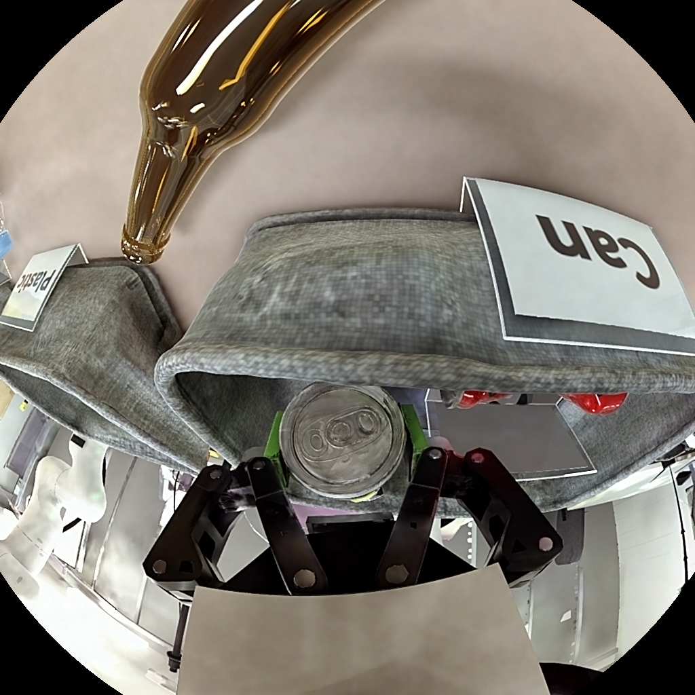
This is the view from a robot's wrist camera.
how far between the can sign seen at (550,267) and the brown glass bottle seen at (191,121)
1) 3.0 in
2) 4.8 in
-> 2
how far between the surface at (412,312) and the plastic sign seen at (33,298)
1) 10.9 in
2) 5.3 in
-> 1
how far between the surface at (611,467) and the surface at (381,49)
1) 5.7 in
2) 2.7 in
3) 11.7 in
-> 3
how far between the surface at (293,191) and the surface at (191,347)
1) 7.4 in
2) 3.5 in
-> 2
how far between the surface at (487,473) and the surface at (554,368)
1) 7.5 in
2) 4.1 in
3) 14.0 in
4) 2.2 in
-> 4
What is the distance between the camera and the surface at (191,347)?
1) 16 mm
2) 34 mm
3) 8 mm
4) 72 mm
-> 4
